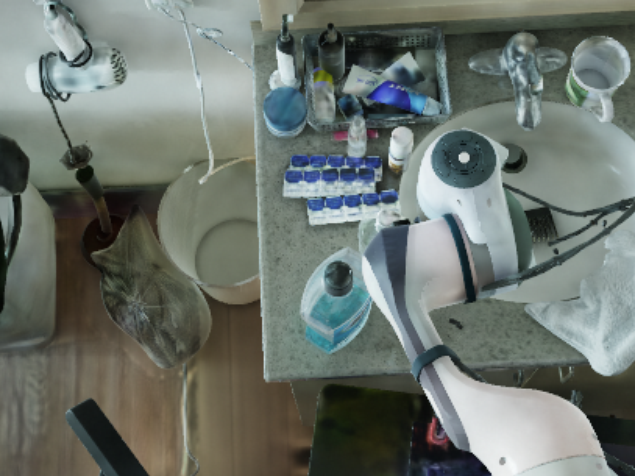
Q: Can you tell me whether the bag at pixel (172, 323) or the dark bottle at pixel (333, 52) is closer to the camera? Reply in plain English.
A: The dark bottle is closer to the camera.
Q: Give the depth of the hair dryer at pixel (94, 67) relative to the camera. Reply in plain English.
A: Estimated at 2.00 m.
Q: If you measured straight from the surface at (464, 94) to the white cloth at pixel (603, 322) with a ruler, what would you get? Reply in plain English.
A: Roughly 0.44 m in a straight line.
